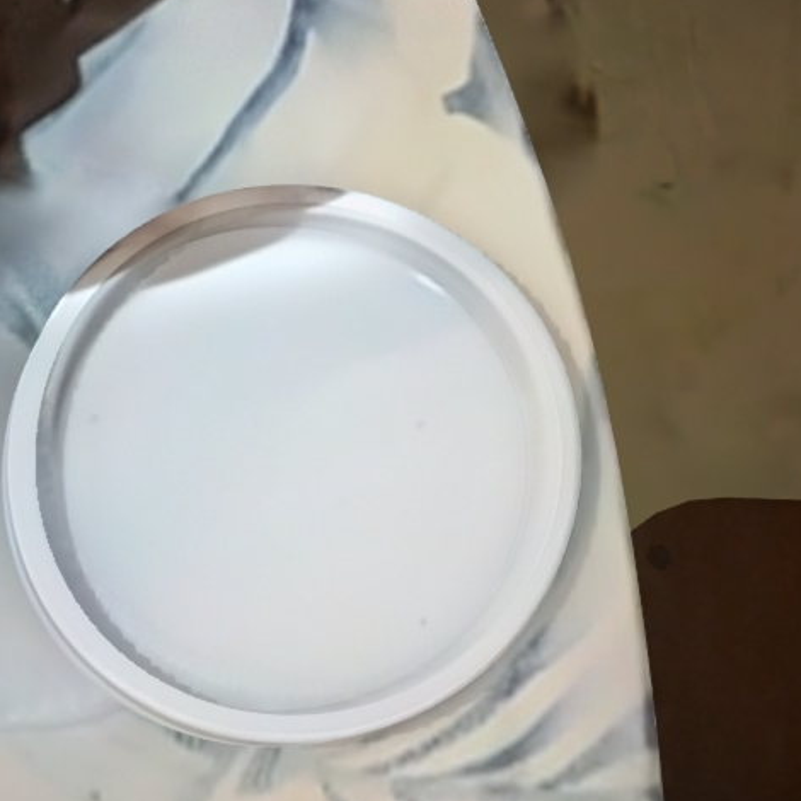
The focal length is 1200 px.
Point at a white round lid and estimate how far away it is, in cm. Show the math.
Pixel: (299, 435)
Endpoints: (1, 465), (582, 465)
Apparent size = 582 - 1 = 581 px
True size ~ 11.9 cm
Distance from the camera = focal length * true size / apparent size = 1200 * 11.9 / 581 = 24.6 cm
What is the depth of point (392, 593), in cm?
24.6
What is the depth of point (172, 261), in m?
0.269
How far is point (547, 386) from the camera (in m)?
0.251
